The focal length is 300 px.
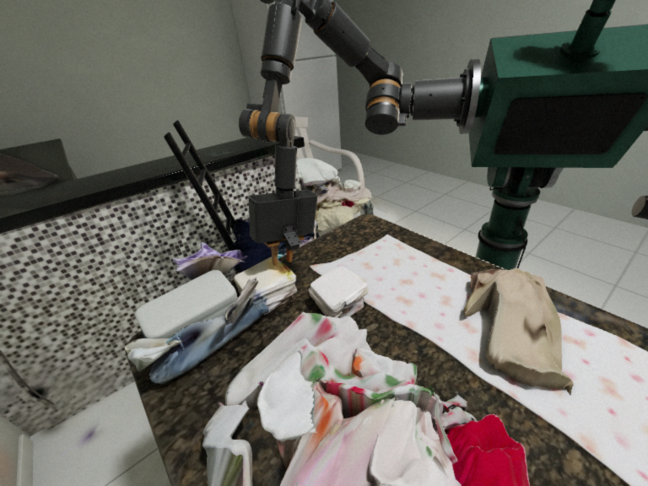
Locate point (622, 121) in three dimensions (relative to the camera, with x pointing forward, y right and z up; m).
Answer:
(0.634, 0.627, 0.256)

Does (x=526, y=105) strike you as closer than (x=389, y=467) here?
No

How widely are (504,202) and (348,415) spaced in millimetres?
806

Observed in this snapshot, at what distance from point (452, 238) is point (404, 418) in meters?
2.063

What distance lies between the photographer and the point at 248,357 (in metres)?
0.581

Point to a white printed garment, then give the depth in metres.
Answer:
(322, 364), 0.441 metres

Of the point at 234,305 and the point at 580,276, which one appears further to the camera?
the point at 580,276

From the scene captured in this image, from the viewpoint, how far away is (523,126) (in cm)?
68.6

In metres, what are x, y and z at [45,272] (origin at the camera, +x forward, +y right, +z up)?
(1.050, -0.968, -0.101)

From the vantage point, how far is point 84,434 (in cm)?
124.8

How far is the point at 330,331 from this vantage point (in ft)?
1.639

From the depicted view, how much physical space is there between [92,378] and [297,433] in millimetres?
1409

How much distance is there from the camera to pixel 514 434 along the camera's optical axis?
435 mm

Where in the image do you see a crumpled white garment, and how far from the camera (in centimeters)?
(283, 400), 41.2 centimeters

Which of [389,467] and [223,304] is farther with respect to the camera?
[223,304]

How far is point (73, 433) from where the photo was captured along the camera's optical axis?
1254 mm

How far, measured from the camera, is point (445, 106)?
2.383 ft

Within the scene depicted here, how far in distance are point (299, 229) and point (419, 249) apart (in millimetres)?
365

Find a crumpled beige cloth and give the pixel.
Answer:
[531,351]

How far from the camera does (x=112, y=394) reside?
1387mm

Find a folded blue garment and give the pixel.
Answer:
(191,347)
